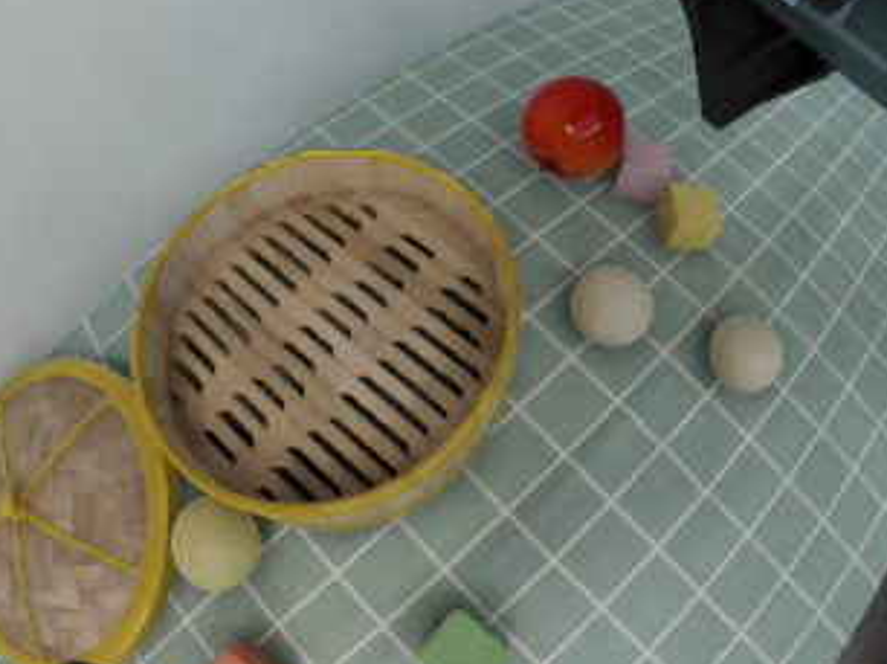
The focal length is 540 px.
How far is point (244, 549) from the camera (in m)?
0.257
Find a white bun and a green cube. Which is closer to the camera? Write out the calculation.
White bun: at (604, 320), depth ≈ 30.5 cm
Green cube: at (444, 650), depth ≈ 24.2 cm
Depths: 24.2 < 30.5
Closer: green cube
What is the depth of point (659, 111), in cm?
40.4
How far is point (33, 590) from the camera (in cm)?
23.3
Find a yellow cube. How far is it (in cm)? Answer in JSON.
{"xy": [679, 218], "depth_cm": 32.4}
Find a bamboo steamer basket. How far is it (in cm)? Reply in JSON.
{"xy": [172, 314], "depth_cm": 29.4}
